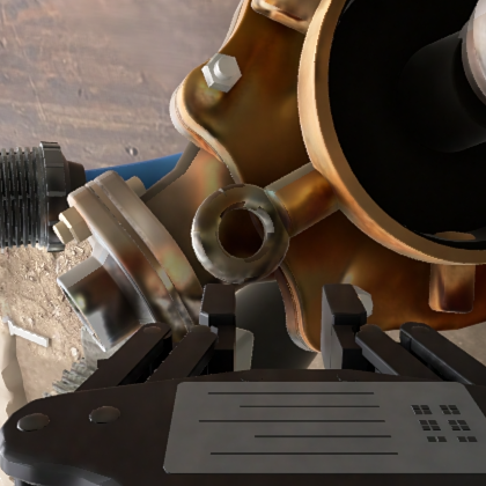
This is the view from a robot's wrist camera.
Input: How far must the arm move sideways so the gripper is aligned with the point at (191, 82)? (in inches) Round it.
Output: 1 inch left
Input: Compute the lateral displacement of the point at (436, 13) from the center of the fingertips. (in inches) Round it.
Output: 3 inches right
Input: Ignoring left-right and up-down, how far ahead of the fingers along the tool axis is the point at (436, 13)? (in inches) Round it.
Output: 5 inches
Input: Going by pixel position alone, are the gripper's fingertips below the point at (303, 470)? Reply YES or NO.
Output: NO
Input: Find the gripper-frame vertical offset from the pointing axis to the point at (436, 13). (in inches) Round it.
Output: 3 inches up
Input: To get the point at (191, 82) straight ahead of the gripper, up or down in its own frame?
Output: up
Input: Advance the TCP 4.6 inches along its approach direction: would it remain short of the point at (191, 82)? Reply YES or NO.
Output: NO
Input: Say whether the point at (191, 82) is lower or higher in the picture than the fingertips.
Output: higher
